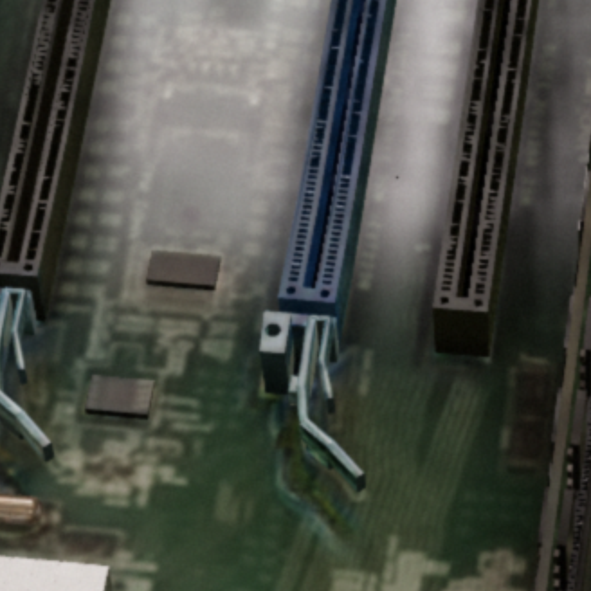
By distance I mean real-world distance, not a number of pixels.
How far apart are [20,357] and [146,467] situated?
23mm

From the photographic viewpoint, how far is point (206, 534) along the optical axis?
2.031 ft

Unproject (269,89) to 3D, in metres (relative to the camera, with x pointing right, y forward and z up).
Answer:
(-0.004, 0.659, 0.029)

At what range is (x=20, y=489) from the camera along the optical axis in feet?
2.05

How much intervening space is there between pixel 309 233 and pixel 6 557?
0.203ft

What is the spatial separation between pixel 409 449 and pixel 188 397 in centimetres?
3.1

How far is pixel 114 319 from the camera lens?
63.9 centimetres

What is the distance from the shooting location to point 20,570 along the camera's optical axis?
61.1 centimetres

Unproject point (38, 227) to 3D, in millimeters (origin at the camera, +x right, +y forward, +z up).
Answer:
(-35, 635, 9)

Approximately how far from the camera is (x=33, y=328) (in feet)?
2.09

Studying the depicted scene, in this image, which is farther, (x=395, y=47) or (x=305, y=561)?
(x=395, y=47)

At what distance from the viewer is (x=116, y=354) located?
2.085ft

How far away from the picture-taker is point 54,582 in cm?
60.9

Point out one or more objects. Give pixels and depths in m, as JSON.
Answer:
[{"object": "ram module", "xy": [564, 422], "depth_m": 0.585}]

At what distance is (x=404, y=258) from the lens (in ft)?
2.10

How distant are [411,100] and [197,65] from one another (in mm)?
31
